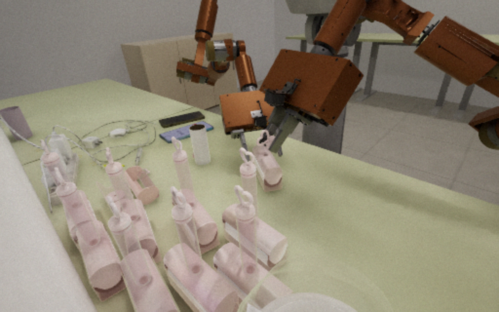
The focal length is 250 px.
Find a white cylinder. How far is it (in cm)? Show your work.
Position in the image: (204, 152)
Edge pixels: (196, 124), (203, 164)
Size in pixels = sqrt((203 - 196)^2 + (164 - 124)^2) = 41 px
True size: about 10.5 cm
Depth = focal length * true size / size in pixels = 250 * 10.5 / 41 = 64.0 cm
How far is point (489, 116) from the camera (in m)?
0.426
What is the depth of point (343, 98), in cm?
36.1
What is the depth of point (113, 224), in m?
0.263
